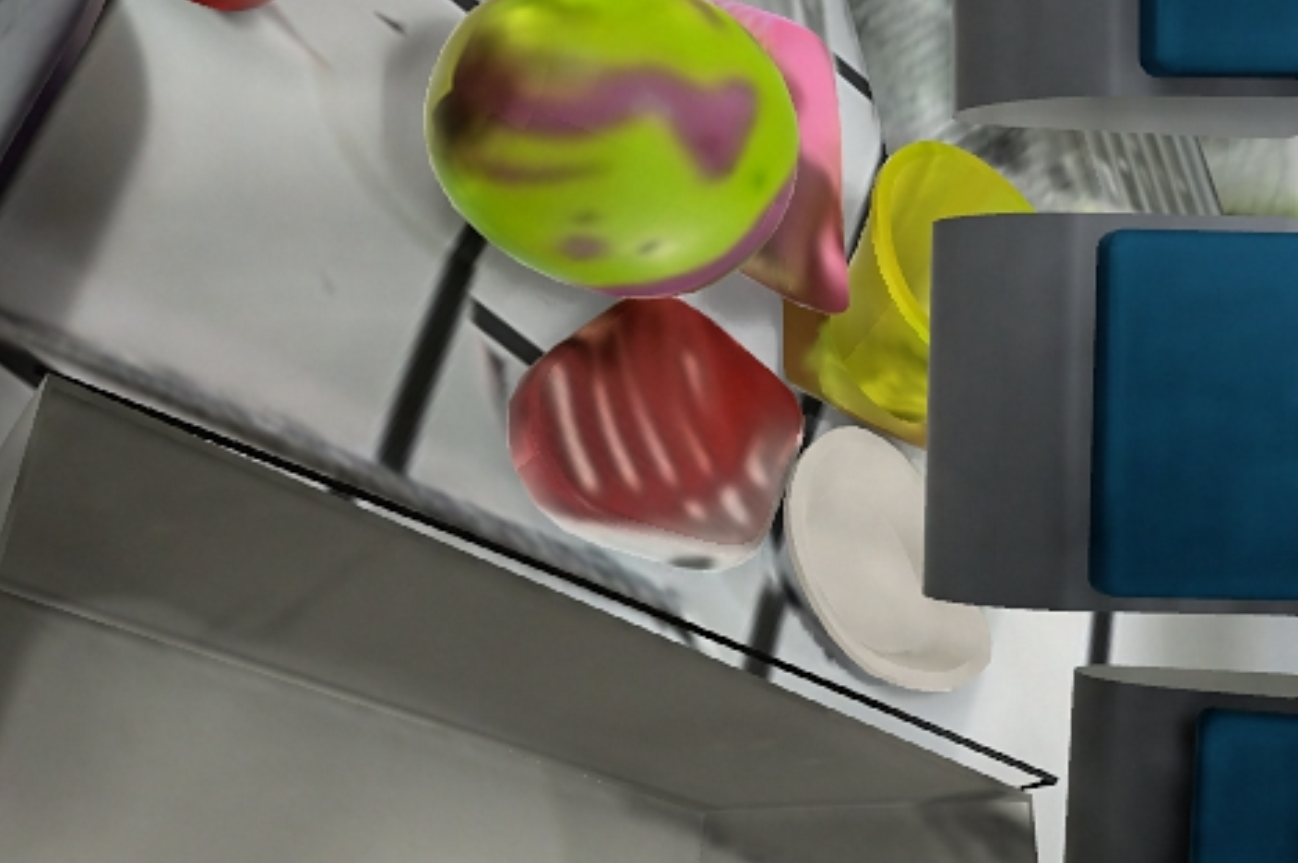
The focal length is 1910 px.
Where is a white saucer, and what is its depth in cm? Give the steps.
Location: (845, 568)
Edges: (817, 437), (934, 690)
Size in pixels = sqrt((934 - 817)**2 + (690 - 437)**2) = 279 px
Physical size ~ 4.4 cm
Distance from the camera = focal length * physical size / size in pixels = 1910 * 4.4 / 279 = 30.1 cm
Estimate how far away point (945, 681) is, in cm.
30.2
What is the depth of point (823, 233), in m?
0.310
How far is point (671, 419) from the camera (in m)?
0.297
